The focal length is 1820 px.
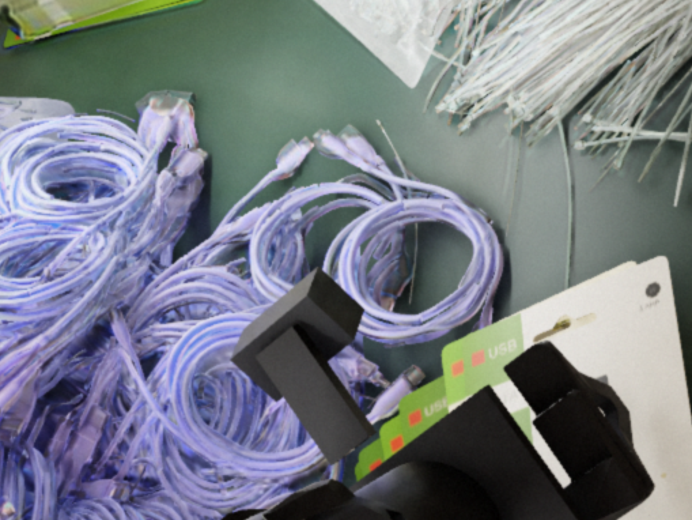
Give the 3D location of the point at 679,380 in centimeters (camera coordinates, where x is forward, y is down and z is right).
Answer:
(72.5, 4.8, 13.3)

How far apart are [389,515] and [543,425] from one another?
0.085 metres

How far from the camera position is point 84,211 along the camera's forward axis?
3.032 ft

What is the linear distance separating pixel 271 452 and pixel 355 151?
0.171m

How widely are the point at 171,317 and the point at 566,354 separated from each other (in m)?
0.237

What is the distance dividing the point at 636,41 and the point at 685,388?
7.85 inches

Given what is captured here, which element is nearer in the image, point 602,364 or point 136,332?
point 602,364

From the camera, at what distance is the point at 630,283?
0.763m

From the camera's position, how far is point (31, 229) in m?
0.925

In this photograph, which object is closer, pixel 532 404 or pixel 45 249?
pixel 532 404

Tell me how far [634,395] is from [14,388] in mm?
291

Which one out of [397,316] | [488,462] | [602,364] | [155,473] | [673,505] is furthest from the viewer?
[155,473]

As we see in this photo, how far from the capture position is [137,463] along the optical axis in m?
0.888

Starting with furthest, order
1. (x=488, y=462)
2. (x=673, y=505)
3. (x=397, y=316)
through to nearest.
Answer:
(x=397, y=316) → (x=673, y=505) → (x=488, y=462)

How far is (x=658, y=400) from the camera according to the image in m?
0.726

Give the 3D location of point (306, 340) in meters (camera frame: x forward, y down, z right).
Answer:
(0.653, 0.029, -0.014)

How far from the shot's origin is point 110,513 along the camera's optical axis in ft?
2.916

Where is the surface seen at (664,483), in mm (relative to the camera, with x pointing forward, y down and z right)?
(707, 87, 123)

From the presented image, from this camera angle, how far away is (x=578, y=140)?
0.852m

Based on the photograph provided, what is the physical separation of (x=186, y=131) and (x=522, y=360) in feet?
1.403

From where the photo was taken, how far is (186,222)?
1.012m

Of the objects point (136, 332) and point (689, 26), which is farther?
point (136, 332)

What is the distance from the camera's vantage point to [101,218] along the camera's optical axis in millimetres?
917
